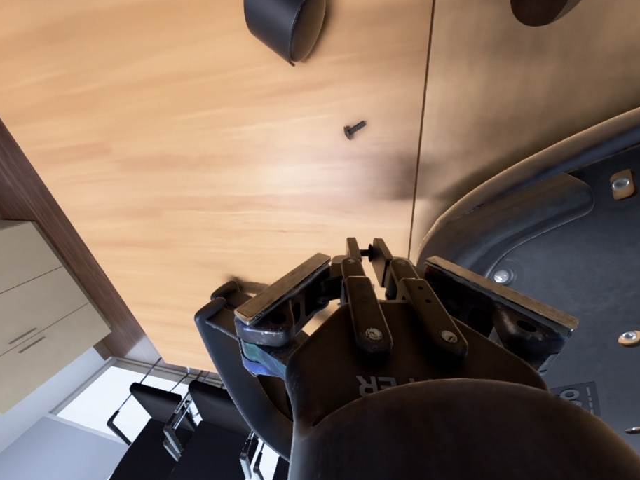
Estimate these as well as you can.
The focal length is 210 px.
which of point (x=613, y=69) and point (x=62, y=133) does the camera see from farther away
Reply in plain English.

As for point (x=613, y=69) and point (x=62, y=133), the farther away is point (x=62, y=133).

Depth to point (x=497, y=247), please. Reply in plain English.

The camera's distance to point (x=497, y=247) comes out to 159 millimeters.

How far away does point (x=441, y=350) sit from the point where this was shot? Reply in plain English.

From the lens, point (x=441, y=350) is about 68 millimeters away.

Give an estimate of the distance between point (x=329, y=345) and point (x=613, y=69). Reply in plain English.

The estimated distance from point (x=613, y=69) to point (x=329, y=345) is 296 millimeters.

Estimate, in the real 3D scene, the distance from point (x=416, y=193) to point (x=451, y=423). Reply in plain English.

The segment joining point (x=416, y=193) and point (x=451, y=423) has a length of 240 millimeters.

